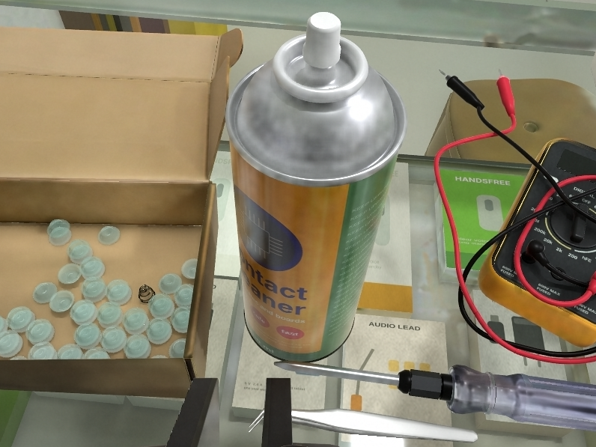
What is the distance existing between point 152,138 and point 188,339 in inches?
5.53

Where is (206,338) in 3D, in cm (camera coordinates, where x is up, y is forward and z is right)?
(-6.1, 29.8, -4.9)

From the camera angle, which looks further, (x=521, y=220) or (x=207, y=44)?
(x=207, y=44)

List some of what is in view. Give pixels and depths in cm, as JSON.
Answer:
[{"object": "spray can", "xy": [297, 291], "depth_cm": 23.8}, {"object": "clear handled screwdriver", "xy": [462, 391], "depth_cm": 27.5}, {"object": "silver tweezers", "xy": [350, 420], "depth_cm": 27.9}]

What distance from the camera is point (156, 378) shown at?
27.4 centimetres

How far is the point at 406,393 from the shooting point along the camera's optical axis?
0.935ft

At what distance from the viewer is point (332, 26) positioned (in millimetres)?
163

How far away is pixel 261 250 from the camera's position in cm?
22.3

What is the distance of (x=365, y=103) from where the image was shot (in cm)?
17.8

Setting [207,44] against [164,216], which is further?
[207,44]

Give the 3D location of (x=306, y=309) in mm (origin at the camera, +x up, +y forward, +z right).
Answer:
(-39, 252, 4)

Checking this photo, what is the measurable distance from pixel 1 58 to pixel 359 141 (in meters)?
0.33

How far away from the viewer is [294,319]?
0.26 metres

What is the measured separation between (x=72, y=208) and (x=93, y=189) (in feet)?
0.08

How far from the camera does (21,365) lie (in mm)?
262

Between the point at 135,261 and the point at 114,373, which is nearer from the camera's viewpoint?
the point at 114,373

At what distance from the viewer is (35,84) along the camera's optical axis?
0.38 m
